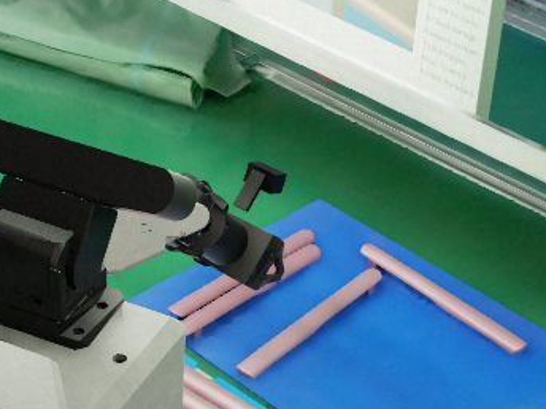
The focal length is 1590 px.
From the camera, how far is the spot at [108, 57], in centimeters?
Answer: 250 cm.
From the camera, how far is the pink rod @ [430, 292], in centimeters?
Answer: 207 cm.
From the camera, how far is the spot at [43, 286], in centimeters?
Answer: 102 cm.
